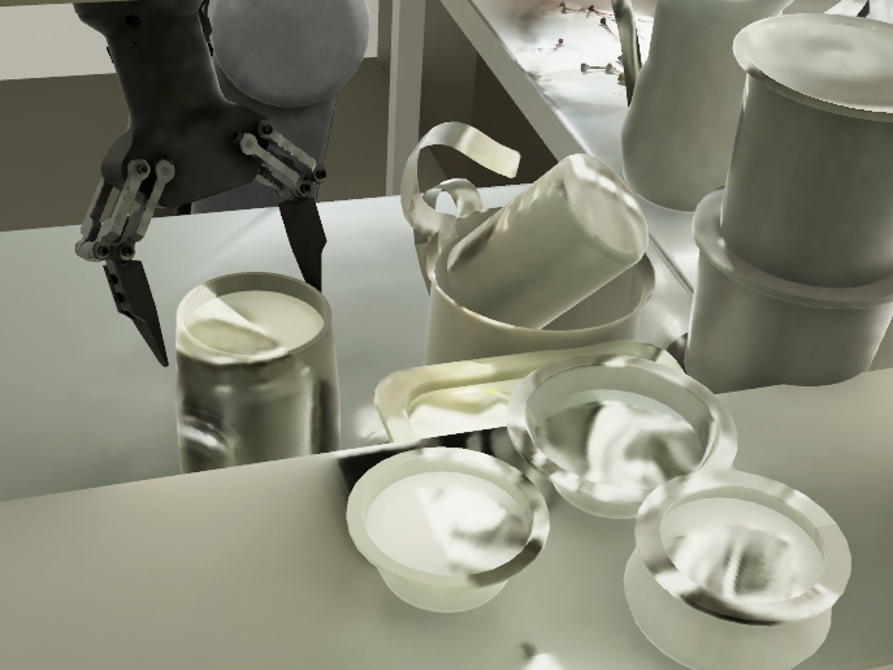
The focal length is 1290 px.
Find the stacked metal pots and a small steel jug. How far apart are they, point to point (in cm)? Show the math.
Stacked metal pots: pixel (809, 137), depth ≈ 60.4 cm
Small steel jug: pixel (543, 223), depth ≈ 72.6 cm
Difference in the image plane ≈ 11.8 cm
Depth difference = 72.6 − 60.4 = 12.2 cm
Distance = √(difference in the image plane² + depth difference²) = √(11.8² + 12.2²) = 17.0 cm
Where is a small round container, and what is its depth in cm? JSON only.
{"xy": [463, 501], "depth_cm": 56.1}
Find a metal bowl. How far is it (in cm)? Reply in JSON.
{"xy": [580, 413], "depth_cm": 61.6}
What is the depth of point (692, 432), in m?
0.611
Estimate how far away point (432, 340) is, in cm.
78.1
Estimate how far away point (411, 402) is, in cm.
70.0
